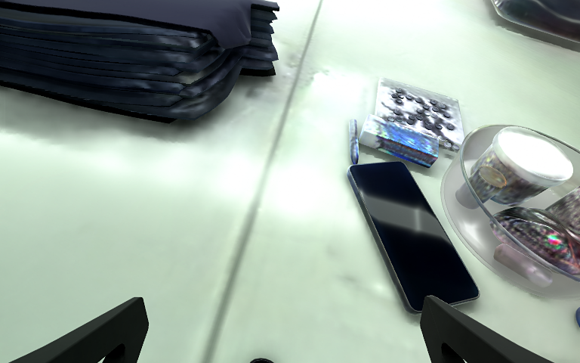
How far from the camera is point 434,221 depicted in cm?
30.6

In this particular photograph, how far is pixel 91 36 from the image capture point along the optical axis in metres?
0.29

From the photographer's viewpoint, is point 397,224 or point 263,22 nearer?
point 397,224

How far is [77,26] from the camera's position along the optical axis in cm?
27.6

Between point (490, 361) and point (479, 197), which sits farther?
point (479, 197)

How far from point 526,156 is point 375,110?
7.04 inches

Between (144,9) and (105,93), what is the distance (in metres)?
0.10

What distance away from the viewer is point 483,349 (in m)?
0.07

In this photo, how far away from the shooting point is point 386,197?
12.43 inches

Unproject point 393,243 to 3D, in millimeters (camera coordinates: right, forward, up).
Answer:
(99, 283, -59)

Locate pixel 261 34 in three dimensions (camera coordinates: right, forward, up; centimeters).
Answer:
(-3.6, 37.9, 18.8)

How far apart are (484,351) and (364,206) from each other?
0.768 feet

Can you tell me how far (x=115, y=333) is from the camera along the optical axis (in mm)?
88

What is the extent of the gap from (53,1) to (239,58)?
191mm

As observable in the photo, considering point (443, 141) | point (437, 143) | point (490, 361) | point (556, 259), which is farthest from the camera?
point (443, 141)

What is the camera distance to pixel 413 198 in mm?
321

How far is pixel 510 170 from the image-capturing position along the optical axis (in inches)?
12.38
